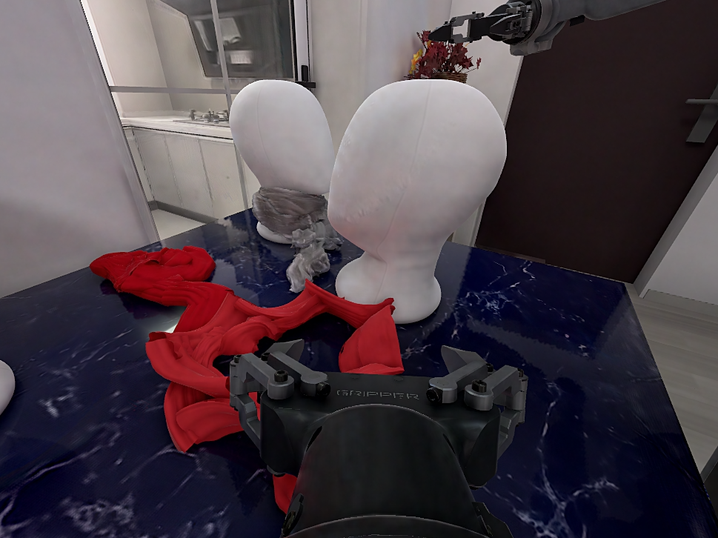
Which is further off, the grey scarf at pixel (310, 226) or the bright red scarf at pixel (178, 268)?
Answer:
The grey scarf
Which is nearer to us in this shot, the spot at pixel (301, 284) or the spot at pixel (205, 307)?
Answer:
The spot at pixel (205, 307)
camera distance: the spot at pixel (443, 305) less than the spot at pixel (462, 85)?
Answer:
No
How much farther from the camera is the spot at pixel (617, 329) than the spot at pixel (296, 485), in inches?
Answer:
13.7 inches
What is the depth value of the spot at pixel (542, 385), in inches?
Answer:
13.1 inches
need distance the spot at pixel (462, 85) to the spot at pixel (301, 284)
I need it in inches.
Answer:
12.8 inches
